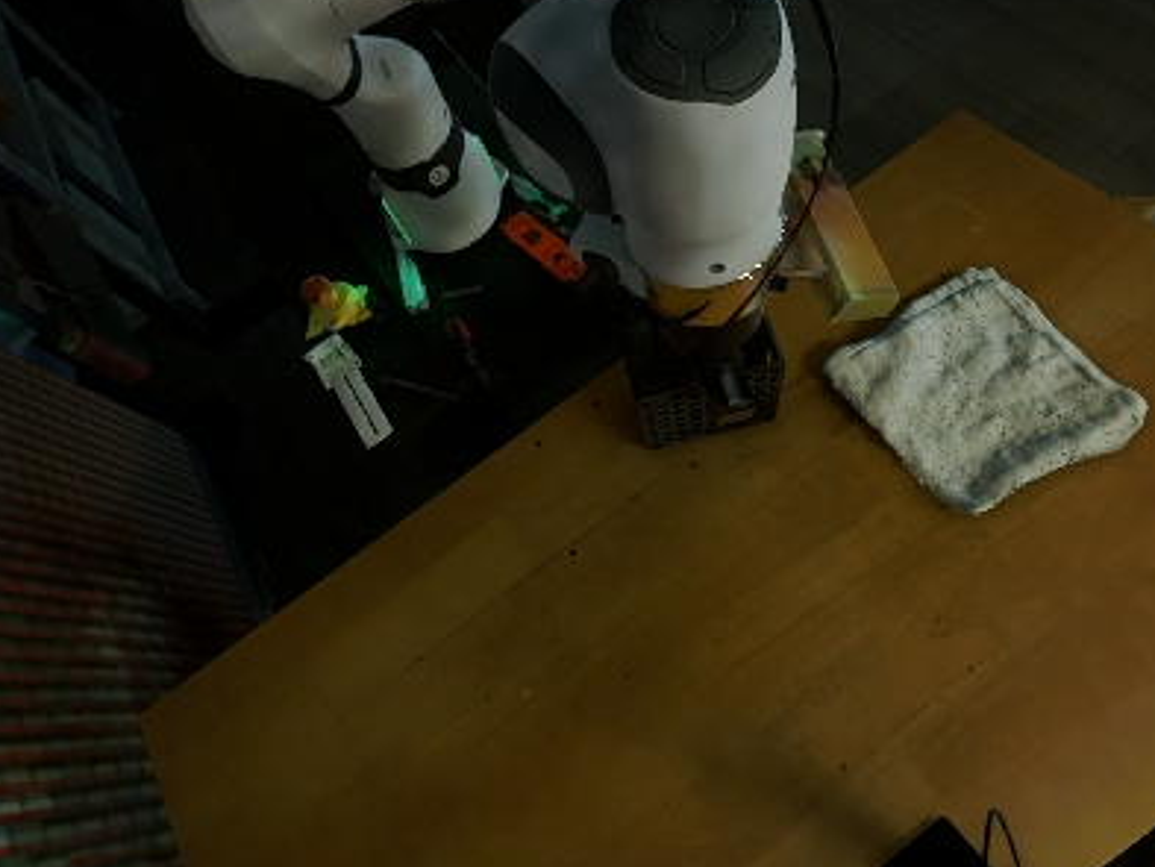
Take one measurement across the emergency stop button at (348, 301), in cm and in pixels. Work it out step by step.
True span ≈ 9.3 cm
Opposite edges: (308, 307), (378, 297)
Apparent span = sqrt((378 - 308)^2 + (307 - 297)^2) = 71 px
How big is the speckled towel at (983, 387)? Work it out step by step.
True span ≈ 20.0 cm
Opposite edges: (910, 306), (1055, 467)
Apparent span = sqrt((1055 - 910)^2 + (467 - 306)^2) = 217 px
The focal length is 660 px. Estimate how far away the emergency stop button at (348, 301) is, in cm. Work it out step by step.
Distance from the camera = focal length * true span / apparent span = 660 * 9.3 / 71 = 86.5 cm
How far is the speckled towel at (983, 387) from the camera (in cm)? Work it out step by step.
Distance from the camera = focal length * true span / apparent span = 660 * 20.0 / 217 = 60.8 cm
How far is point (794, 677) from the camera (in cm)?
60.4
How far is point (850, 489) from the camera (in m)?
0.649
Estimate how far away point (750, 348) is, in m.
0.680
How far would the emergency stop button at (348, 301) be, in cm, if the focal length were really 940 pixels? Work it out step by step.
Distance from the camera = focal length * true span / apparent span = 940 * 9.3 / 71 = 123.1 cm
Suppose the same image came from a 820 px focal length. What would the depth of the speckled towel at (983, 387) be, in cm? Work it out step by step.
Distance from the camera = focal length * true span / apparent span = 820 * 20.0 / 217 = 75.6 cm
